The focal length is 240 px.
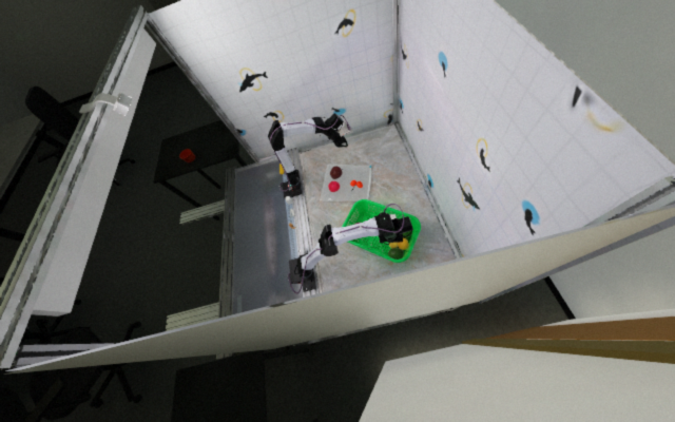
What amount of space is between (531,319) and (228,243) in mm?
2079

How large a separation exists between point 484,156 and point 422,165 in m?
0.686

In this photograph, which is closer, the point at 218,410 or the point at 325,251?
the point at 325,251

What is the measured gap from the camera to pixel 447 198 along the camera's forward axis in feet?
3.986

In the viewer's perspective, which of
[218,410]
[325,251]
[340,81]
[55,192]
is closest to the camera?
[55,192]

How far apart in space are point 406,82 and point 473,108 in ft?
2.215

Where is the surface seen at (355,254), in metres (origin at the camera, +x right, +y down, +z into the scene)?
(0.100, 0.238, 1.322)

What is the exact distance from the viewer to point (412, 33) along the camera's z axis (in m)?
1.079

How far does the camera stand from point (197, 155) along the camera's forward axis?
196.9cm

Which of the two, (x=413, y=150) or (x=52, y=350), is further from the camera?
(x=413, y=150)

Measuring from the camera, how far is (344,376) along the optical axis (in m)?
1.735

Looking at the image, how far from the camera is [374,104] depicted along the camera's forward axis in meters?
1.591

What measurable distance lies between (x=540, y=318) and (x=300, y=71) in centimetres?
218.7

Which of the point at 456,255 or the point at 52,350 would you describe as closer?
the point at 52,350

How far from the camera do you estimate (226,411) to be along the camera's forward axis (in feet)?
3.646

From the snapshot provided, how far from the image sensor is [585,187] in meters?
0.473

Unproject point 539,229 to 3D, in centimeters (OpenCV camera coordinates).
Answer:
(52.4, 4.8, 63.2)

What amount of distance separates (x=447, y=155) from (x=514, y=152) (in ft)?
1.431

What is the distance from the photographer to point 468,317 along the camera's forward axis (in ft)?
5.704

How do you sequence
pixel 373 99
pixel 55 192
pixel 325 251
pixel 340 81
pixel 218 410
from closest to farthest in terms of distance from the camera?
1. pixel 55 192
2. pixel 325 251
3. pixel 218 410
4. pixel 340 81
5. pixel 373 99

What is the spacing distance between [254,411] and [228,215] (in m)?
1.082

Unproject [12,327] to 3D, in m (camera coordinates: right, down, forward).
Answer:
(-0.550, 0.197, 0.412)

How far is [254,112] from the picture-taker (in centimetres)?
147.2
